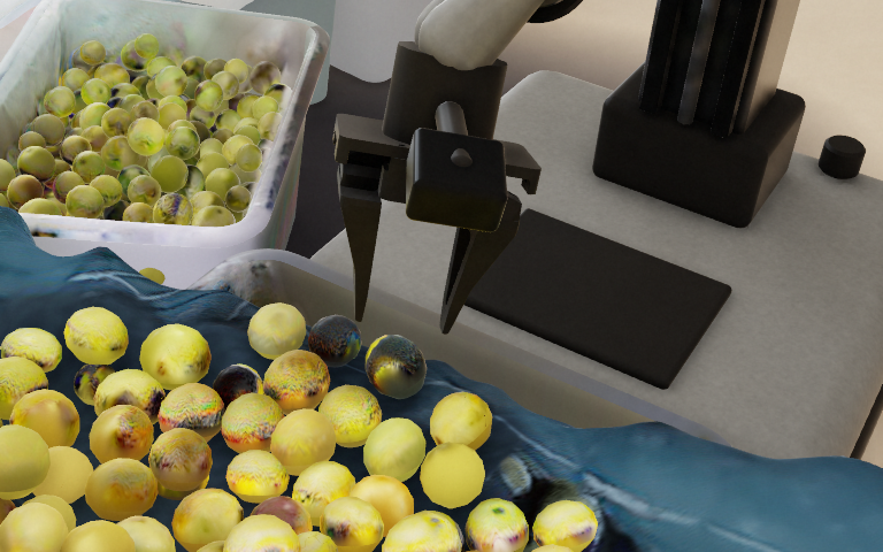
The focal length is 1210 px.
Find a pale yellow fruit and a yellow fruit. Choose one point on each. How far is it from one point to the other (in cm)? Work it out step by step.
Pale yellow fruit: at (281, 319), depth ≈ 66.5 cm
Yellow fruit: at (292, 439), depth ≈ 60.5 cm
Offset across the image ≈ 6.0 cm
Depth offset = 66.5 − 60.5 = 6.0 cm
Straight-line distance = √(offset across the image² + depth offset²) = √(6.0² + 6.0²) = 8.5 cm
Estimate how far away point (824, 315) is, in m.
1.013
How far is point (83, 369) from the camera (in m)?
0.658
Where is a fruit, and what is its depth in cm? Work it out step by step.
Position in the image: (402, 369)
Edge pixels: (396, 334), (396, 399)
Apparent span = 399 − 334 = 65 px
Real span ≈ 3.5 cm
Depth = focal length × real span / apparent span = 1210 × 3.5 / 65 = 65.2 cm
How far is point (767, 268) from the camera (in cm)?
106.0
